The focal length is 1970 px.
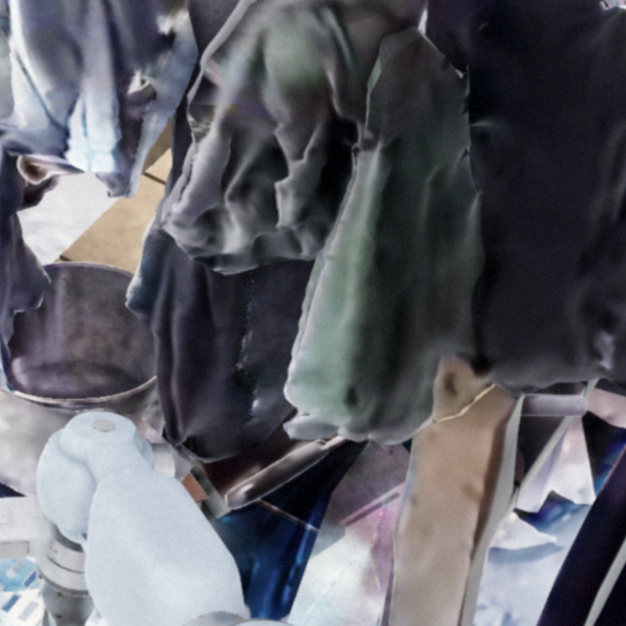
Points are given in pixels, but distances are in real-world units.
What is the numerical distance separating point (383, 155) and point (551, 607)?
99.5 centimetres

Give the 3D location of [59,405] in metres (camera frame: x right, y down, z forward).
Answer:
(-0.248, 0.091, 1.924)

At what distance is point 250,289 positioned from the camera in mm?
1602

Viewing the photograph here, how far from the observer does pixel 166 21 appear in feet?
4.541

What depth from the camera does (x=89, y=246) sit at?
2288 millimetres

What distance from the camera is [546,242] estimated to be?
4.436 feet

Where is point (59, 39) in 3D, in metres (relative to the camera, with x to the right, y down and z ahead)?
(-0.180, -0.194, 1.399)

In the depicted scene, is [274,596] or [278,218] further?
[274,596]

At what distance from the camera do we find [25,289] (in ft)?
5.541

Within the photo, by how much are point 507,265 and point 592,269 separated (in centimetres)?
6.0

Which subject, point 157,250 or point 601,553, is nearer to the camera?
point 157,250

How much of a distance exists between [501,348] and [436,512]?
0.972ft

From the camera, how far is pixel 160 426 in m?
2.048

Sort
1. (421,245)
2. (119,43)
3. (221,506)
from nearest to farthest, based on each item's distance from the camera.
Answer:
(421,245) → (119,43) → (221,506)

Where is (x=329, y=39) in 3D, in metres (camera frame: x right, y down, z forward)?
(0.010, -0.172, 1.242)

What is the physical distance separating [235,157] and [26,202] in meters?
0.348

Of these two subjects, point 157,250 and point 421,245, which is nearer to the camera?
point 421,245

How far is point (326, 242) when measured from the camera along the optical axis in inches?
51.74

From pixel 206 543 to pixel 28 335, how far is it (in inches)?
29.31

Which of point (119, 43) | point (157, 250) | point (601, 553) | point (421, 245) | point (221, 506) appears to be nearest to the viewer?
point (421, 245)

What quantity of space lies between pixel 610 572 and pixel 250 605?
1.491 ft

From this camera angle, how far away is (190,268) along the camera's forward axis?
1.546 metres

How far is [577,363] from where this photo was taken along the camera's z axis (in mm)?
1463
